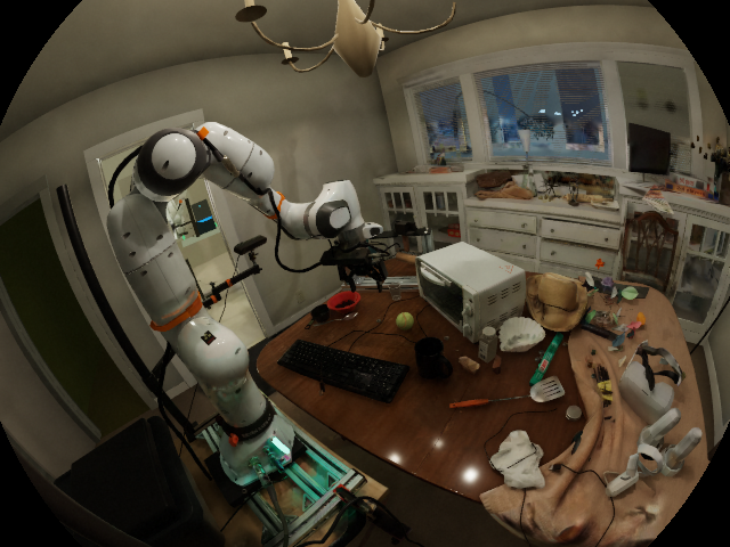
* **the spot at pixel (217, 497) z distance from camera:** 460 millimetres.
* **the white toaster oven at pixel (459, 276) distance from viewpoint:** 815 millimetres.
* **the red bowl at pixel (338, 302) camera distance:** 1195 millimetres.
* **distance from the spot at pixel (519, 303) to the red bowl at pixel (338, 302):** 748 millimetres.
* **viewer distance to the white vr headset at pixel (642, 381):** 376 millimetres.
